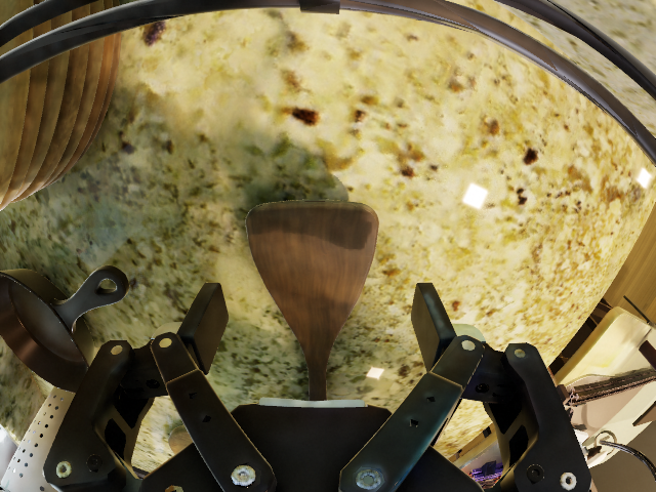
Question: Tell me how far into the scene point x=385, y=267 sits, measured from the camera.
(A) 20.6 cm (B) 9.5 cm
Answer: (A)

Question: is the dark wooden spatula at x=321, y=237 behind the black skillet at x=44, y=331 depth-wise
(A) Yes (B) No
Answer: (B)

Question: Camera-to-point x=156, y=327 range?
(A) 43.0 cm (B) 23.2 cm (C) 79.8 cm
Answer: (B)

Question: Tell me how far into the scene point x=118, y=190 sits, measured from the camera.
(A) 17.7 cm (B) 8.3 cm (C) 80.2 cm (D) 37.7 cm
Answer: (A)

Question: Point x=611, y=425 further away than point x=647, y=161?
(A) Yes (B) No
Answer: (A)

